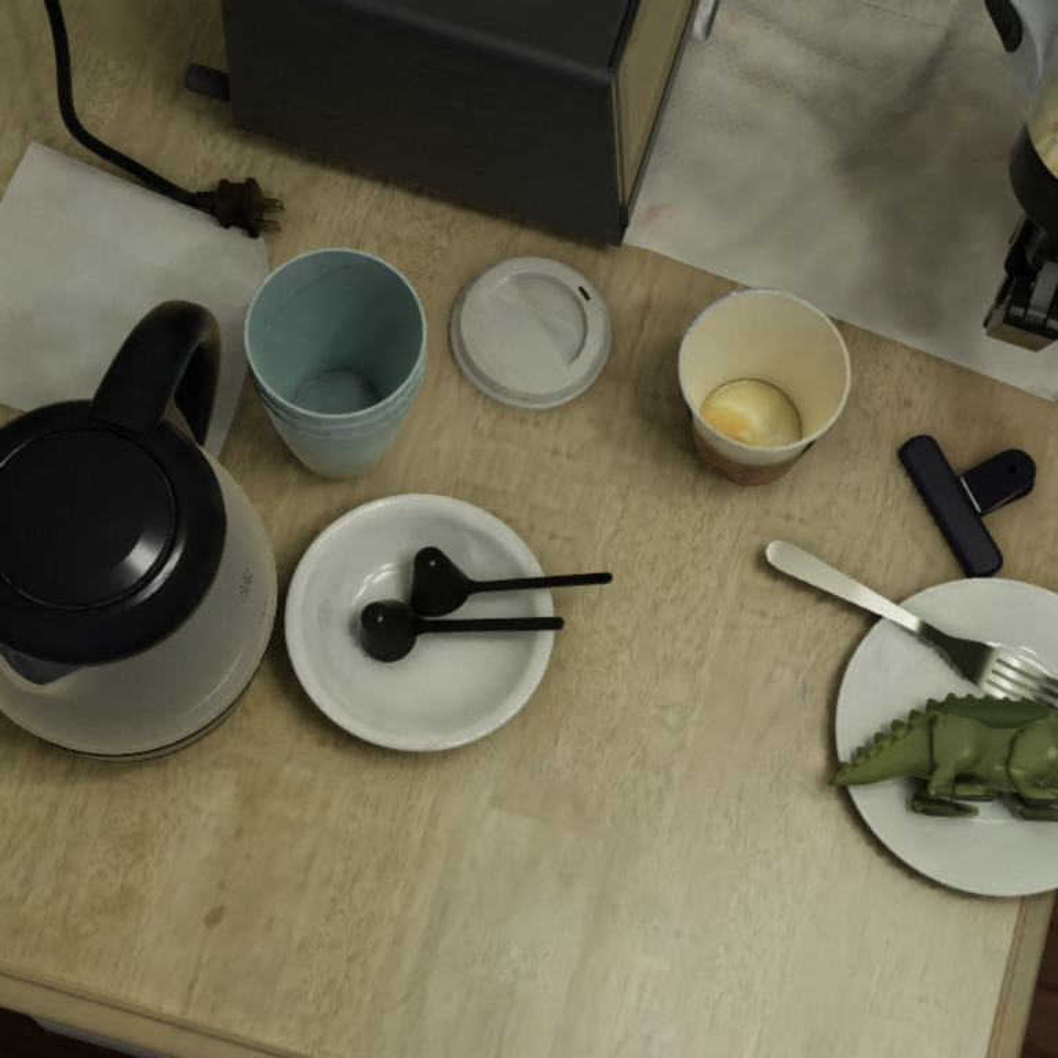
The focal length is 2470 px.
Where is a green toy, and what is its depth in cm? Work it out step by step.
Location: (956, 747)
Endpoints: (941, 816), (947, 695)
Size in the image = √((947 − 941)² + (816 − 695)²) = 121 px
Physical size ≈ 6.4 cm
Distance from the camera = focal length × physical size ÷ size in the image = 2470 × 6.4 ÷ 121 = 130.6 cm
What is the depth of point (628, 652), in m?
1.34
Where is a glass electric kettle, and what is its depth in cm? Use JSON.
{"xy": [139, 565], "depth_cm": 110.4}
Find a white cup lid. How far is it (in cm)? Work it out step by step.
Location: (546, 356)
Endpoints: (450, 333), (610, 333)
Size in the image = 610 − 450 = 160 px
Physical size ≈ 8.9 cm
Distance from the camera = focal length × physical size ÷ size in the image = 2470 × 8.9 ÷ 160 = 137.4 cm
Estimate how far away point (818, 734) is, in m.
1.33
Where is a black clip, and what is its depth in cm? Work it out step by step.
Location: (969, 544)
Endpoints: (932, 517), (1033, 460)
Size in the image = √((1033 − 932)² + (517 − 460)²) = 116 px
Physical size ≈ 6.3 cm
Distance from the camera = focal length × physical size ÷ size in the image = 2470 × 6.3 ÷ 116 = 134.1 cm
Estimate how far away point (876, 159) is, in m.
1.43
